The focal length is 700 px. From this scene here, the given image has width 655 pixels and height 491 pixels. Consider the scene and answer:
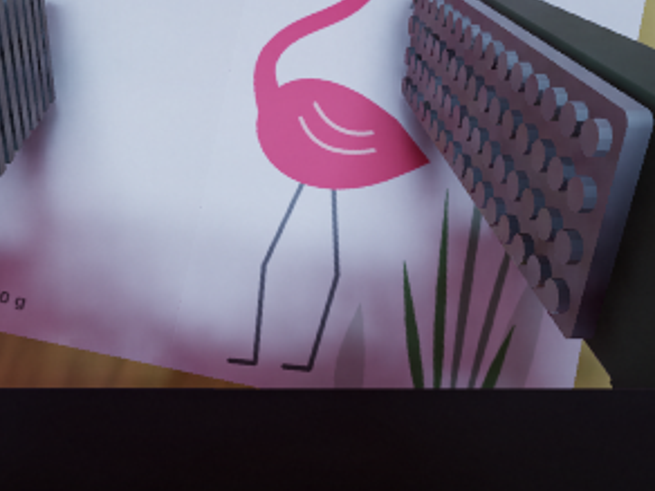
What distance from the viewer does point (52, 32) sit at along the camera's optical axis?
117mm

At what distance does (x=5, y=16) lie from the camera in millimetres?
89

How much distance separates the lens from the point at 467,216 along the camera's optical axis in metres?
0.13

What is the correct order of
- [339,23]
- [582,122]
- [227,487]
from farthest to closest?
[339,23], [582,122], [227,487]

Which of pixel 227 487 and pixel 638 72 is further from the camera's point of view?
pixel 638 72

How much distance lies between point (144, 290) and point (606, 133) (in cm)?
8.5

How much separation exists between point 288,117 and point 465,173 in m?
0.04

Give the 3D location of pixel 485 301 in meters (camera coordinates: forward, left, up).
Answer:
(0.128, -0.027, -0.009)

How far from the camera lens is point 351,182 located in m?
0.12

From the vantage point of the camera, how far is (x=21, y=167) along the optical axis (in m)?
0.12

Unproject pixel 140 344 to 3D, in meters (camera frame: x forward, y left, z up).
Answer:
(0.122, 0.033, -0.017)

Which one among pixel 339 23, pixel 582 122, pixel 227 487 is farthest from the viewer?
pixel 339 23

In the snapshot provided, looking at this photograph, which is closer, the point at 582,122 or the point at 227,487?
the point at 227,487

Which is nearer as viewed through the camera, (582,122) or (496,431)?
(496,431)

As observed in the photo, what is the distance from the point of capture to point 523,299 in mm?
129

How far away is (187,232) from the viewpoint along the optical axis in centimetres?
12.2

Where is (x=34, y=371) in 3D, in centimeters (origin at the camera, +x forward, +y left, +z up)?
(12.1, 5.2, -2.2)

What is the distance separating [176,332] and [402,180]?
4.8 cm

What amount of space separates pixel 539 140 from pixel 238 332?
0.07 m

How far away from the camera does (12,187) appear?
117 millimetres

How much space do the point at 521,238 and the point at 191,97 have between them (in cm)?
6.9

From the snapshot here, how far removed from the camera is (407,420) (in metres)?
0.03

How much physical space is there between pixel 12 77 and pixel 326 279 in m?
0.06
